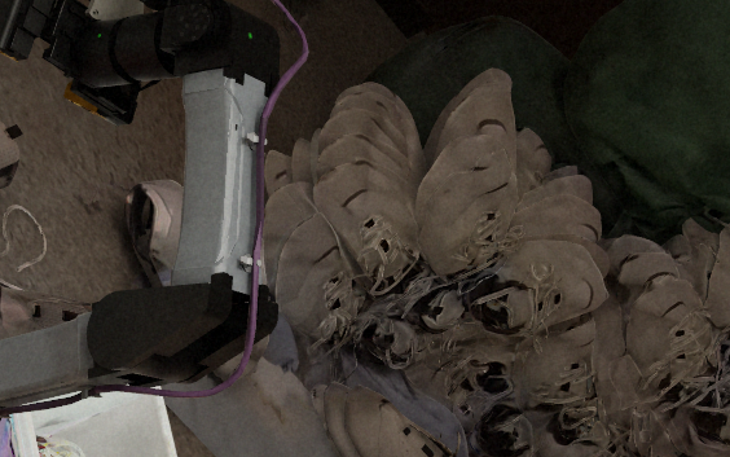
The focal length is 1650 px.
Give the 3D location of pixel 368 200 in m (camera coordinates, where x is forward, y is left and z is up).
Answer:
(2.396, -0.005, 0.041)

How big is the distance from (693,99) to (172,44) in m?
1.296

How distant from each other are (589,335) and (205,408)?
66.2 centimetres

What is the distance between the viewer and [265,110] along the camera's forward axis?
1.341 m

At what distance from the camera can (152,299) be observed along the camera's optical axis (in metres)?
1.297

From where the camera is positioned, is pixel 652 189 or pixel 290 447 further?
pixel 652 189

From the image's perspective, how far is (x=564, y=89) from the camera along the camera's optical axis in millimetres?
2647

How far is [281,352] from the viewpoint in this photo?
241.7 centimetres

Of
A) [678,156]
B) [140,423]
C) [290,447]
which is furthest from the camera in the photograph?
[678,156]

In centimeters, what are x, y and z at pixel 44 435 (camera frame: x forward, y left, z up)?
(189.0, 36.6, -23.7)

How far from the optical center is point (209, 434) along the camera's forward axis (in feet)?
7.193

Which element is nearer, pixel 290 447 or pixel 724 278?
pixel 290 447

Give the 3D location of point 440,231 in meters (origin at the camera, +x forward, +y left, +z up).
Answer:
(2.372, -0.109, -0.004)

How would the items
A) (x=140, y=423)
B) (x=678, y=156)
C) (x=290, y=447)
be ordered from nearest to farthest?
(x=140, y=423)
(x=290, y=447)
(x=678, y=156)

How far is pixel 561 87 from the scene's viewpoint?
2.729m

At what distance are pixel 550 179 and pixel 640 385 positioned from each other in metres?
0.353

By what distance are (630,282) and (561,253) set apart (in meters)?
0.135

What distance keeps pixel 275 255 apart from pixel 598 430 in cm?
61.5

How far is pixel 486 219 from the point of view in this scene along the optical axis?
238.4 cm

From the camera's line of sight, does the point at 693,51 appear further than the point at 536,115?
No

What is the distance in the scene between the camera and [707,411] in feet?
8.455

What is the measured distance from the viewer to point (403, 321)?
100.04 inches

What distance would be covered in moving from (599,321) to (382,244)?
40.6 cm
